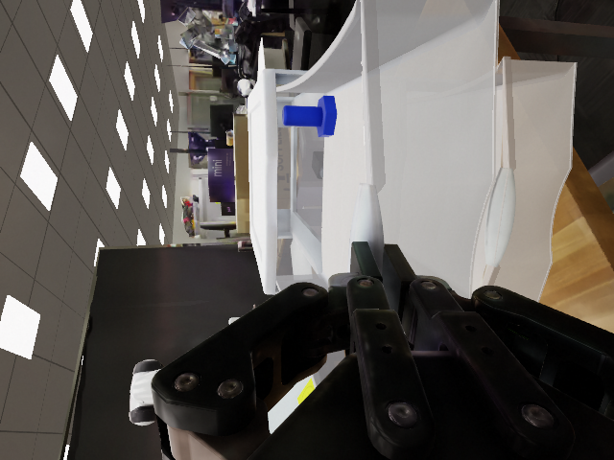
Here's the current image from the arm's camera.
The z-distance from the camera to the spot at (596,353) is 9.4 cm.
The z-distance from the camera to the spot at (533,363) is 11.6 cm.
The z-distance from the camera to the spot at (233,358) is 8.7 cm.
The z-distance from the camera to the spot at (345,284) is 13.4 cm.
